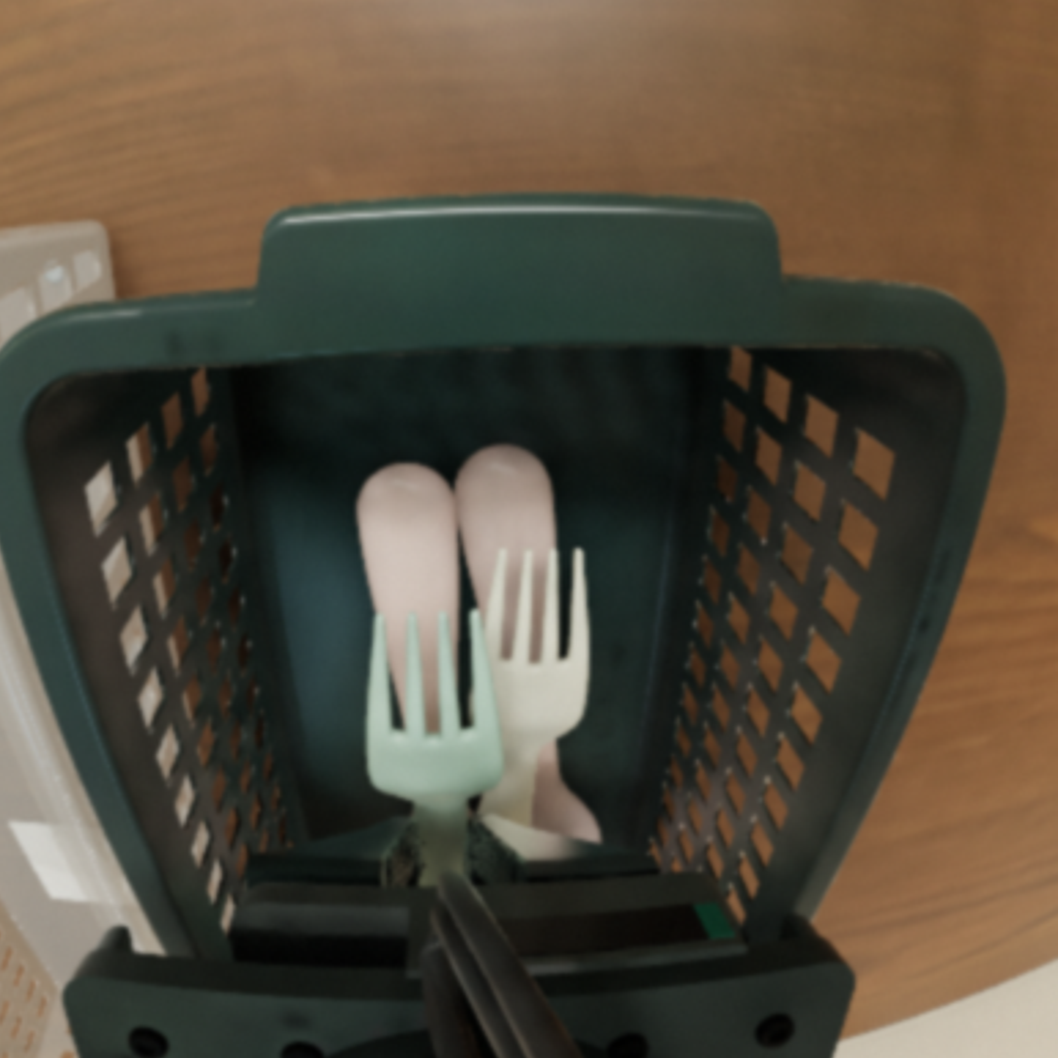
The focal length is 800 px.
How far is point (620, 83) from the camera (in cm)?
14.1
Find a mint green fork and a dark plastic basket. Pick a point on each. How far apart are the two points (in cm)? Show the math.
Mint green fork: pixel (448, 760), depth ≈ 14.2 cm
Dark plastic basket: pixel (470, 357), depth ≈ 16.6 cm
Difference across the image ≈ 7.9 cm
Depth difference = 16.6 − 14.2 = 2.4 cm
Total distance = √(difference across the image² + depth difference²) = √(7.9² + 2.4²) = 8.3 cm
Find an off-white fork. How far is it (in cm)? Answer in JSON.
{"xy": [533, 689], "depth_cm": 16.8}
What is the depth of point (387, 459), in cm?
17.6
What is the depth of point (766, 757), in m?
0.145
